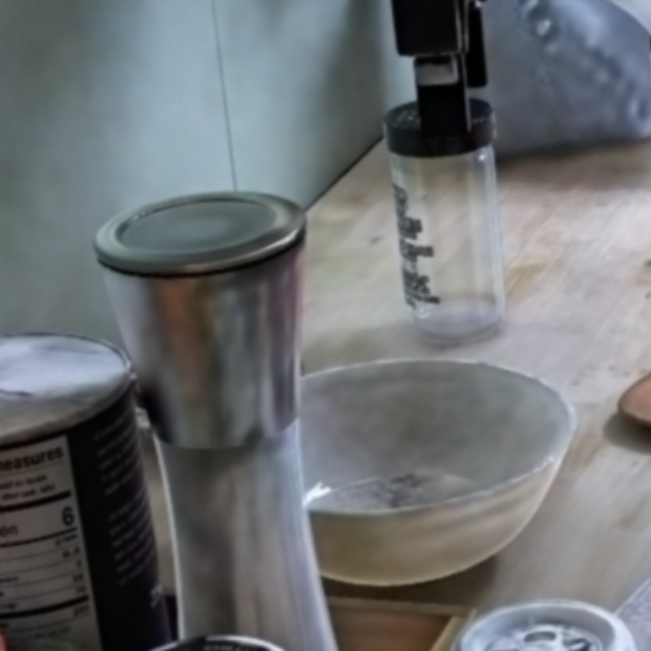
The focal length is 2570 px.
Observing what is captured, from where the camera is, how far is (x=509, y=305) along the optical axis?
48.87 inches

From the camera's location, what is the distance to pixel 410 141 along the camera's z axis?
1165mm

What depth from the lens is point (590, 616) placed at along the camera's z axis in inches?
27.71

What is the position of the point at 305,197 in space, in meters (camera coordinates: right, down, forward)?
(-0.011, -0.070, 1.421)

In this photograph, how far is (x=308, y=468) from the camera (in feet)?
3.385

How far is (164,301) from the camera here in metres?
0.753

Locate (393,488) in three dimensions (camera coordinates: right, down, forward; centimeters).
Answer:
(2.7, 6.6, 103.4)

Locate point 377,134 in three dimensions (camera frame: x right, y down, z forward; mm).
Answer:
(31, -113, 1525)

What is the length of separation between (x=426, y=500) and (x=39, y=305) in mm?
212

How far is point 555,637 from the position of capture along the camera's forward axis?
0.701 metres

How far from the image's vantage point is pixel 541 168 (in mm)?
1433

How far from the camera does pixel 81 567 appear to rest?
0.796 meters

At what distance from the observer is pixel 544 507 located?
1.027m

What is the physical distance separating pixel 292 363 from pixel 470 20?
45.7cm
